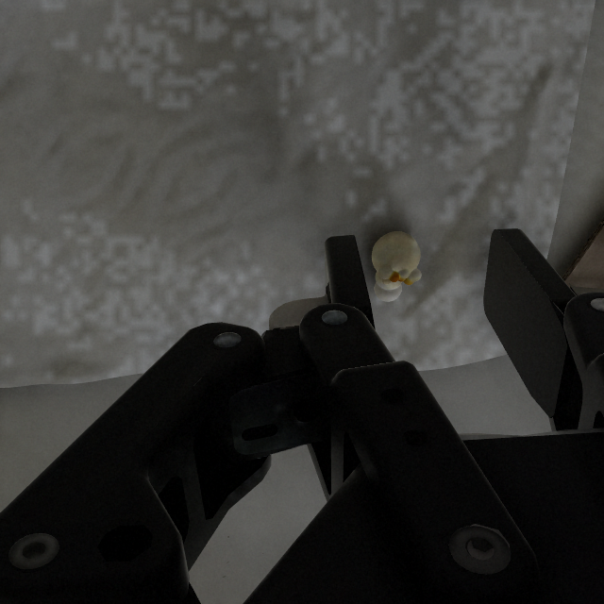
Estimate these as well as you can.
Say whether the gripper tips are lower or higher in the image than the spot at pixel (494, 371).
In the image, the gripper tips appear higher than the spot at pixel (494, 371).
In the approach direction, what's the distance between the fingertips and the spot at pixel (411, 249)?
Estimated 0.7 centimeters.
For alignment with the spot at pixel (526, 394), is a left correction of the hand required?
No
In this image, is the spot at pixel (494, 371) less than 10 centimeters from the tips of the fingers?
Yes
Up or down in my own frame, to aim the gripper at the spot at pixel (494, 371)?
Shift down.
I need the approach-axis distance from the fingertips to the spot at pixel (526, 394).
Looks like 1.7 centimeters.
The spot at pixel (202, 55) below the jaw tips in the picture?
No.
